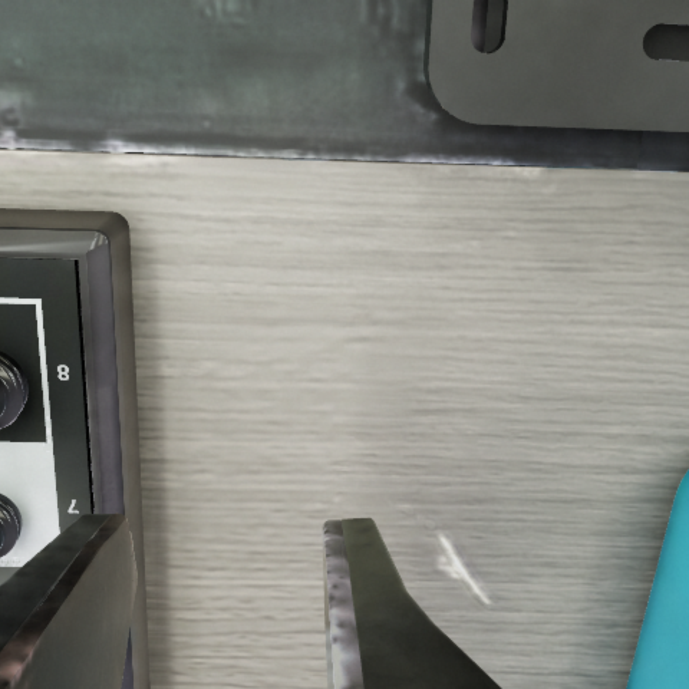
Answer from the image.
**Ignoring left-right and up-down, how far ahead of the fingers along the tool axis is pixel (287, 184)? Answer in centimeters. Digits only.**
8.0

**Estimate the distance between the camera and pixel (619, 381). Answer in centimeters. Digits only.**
21.2

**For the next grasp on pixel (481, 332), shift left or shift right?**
right

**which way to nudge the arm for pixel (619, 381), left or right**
right

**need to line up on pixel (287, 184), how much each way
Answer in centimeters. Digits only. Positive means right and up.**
(0.5, 6.0)

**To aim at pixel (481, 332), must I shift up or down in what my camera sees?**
up

